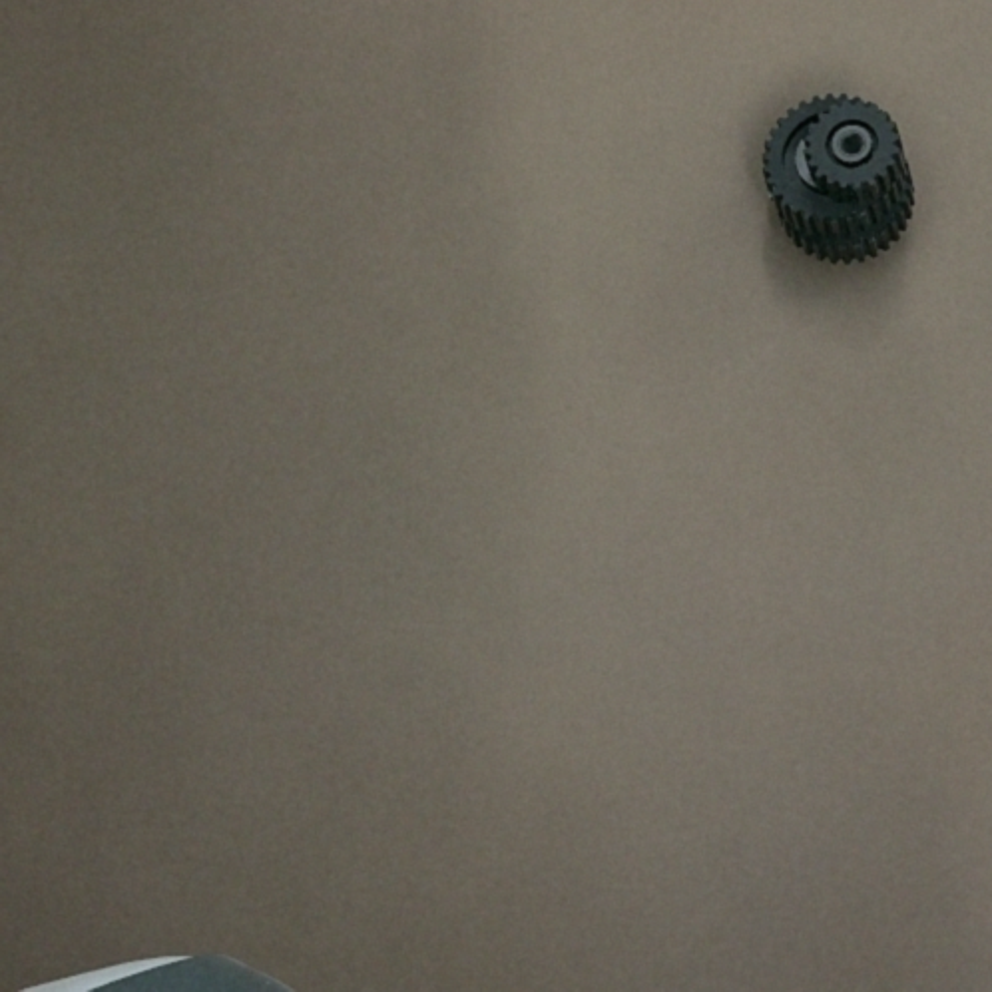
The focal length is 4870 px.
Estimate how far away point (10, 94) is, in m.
1.186
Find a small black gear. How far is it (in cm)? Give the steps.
Pixel: (831, 150)
Edge pixels: (808, 167), (900, 136)
Apparent size = sqrt((900 - 808)**2 + (167 - 136)**2) = 97 px
Real size ~ 2.2 cm
Depth = focal length * real size / apparent size = 4870 * 2.2 / 97 = 110.5 cm
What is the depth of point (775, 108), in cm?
115.5
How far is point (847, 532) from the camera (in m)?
1.114
